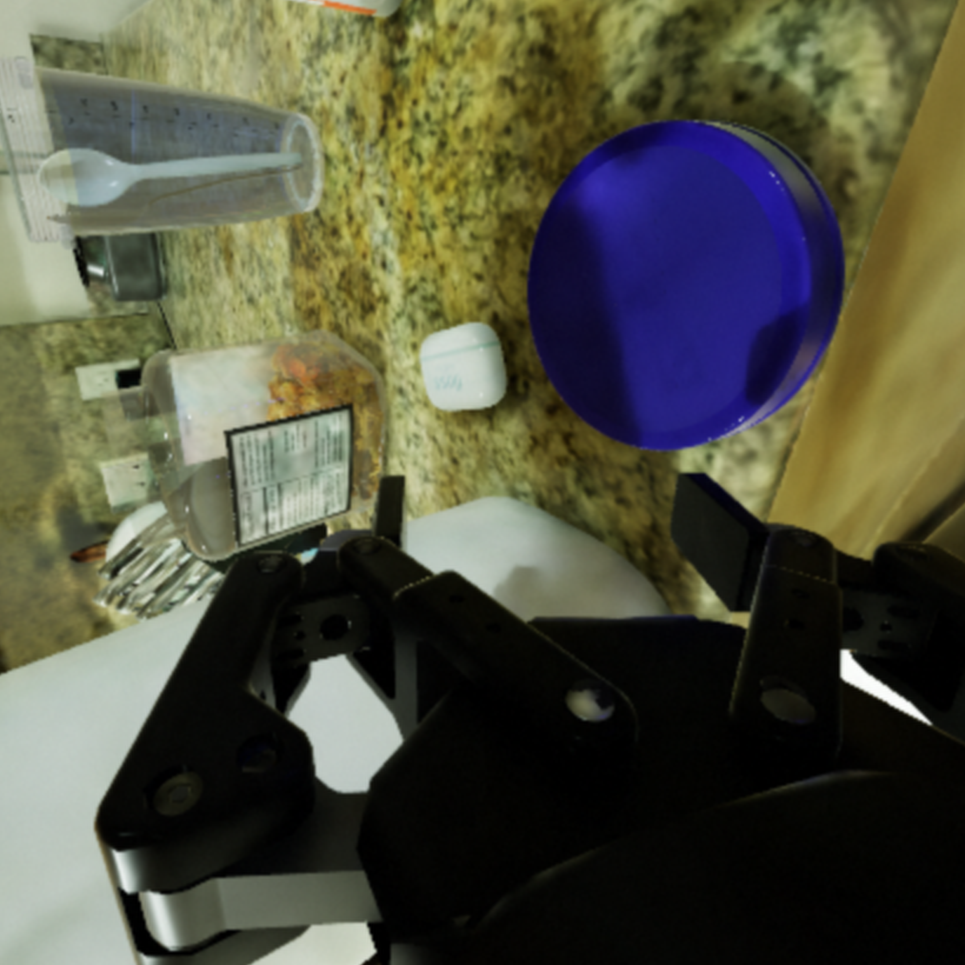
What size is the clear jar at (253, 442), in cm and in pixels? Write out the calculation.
True size: about 20.5 cm
Edges: (115, 470), (385, 416)
Size in pixels = sqrt((385 - 115)^2 + (470 - 416)^2) = 275 px
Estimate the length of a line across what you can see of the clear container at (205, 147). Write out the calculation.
True size: about 9.0 cm
Edges: (132, 232), (159, 84)
Size in pixels = sqrt((159 - 132)^2 + (232 - 84)^2) = 150 px
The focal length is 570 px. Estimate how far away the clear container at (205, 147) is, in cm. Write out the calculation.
Distance from the camera = focal length * true size / size in pixels = 570 * 9.0 / 150 = 34.2 cm
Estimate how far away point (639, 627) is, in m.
0.097
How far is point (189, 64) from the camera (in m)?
0.608
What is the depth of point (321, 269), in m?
0.453
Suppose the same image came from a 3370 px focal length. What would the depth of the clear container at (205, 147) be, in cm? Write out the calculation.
Distance from the camera = focal length * true size / size in pixels = 3370 * 9.0 / 150 = 202.2 cm
